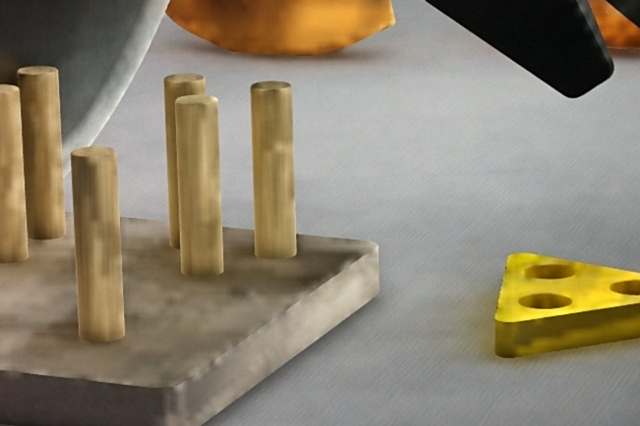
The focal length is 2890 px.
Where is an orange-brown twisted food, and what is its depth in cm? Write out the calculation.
Pixel: (232, 9)
Edge pixels: (168, 15), (395, 18)
Apparent size = √((395 − 168)² + (18 − 15)²) = 227 px
True size ≈ 7.5 cm
Depth = focal length × true size / apparent size = 2890 × 7.5 / 227 = 95.5 cm
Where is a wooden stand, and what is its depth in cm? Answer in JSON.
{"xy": [110, 297], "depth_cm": 57.3}
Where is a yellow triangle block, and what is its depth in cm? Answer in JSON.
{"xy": [555, 310], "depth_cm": 60.6}
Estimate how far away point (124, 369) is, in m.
0.558
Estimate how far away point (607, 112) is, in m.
0.818
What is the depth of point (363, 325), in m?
0.625
